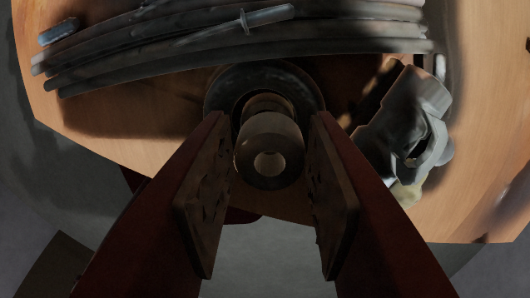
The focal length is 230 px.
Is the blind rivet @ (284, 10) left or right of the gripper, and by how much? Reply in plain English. The left/right gap between the gripper fingers and the blind rivet @ (284, 10) measures 0.2 in right.
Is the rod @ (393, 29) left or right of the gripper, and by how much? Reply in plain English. The left/right gap between the gripper fingers and the rod @ (393, 29) measures 1.8 in right.
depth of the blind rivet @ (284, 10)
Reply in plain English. Seen from the camera, the blind rivet @ (284, 10) lies at a depth of 2.6 in.
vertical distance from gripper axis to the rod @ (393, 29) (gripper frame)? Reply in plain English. The up/down offset of the rod @ (393, 29) from the tool axis, in the gripper's frame, is 1.5 in up.
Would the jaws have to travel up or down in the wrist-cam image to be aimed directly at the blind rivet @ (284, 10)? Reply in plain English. Judging by the wrist camera, the tool tip reaches alignment with the blind rivet @ (284, 10) by moving up.
